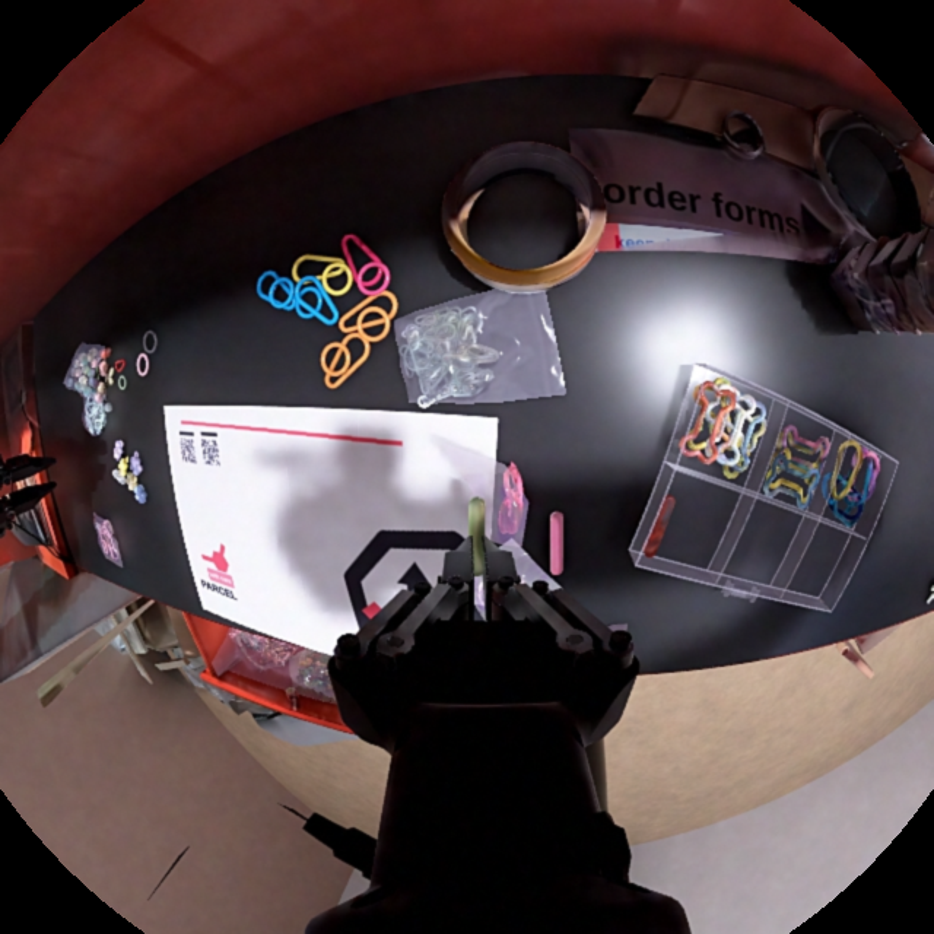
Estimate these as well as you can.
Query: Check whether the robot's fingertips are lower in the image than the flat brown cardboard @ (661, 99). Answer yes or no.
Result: Yes.
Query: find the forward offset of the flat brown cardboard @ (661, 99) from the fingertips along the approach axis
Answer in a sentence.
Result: The along-axis distance from the fingertips to the flat brown cardboard @ (661, 99) works out to 0.020 meters.
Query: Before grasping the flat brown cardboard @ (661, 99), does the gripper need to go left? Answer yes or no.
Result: No.
